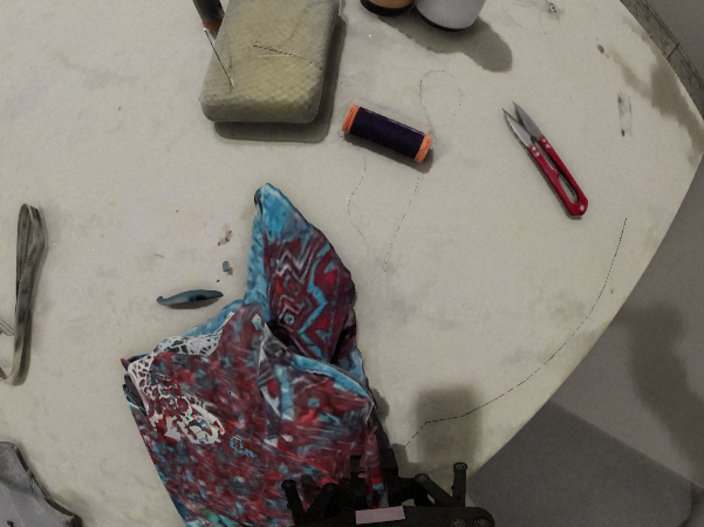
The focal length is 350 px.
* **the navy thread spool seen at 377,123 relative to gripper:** 0.01 m right, 0.19 m up, 0.06 m forward.
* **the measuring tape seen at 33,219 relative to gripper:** 0.26 m left, 0.15 m up, 0.05 m forward.
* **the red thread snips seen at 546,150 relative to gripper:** 0.14 m right, 0.19 m up, 0.08 m forward.
